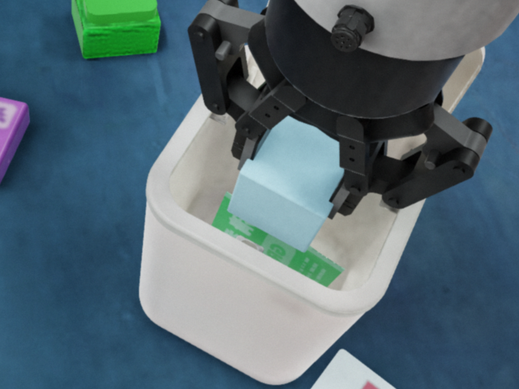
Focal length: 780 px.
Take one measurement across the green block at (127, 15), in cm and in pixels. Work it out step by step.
True span ~ 7.4 cm
Edge pixels: (73, 20), (158, 13)
Apparent span = sqrt((158 - 73)**2 + (20 - 13)**2) = 85 px
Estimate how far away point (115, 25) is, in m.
0.618
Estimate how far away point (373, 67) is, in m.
0.257
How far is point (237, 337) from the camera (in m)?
0.482
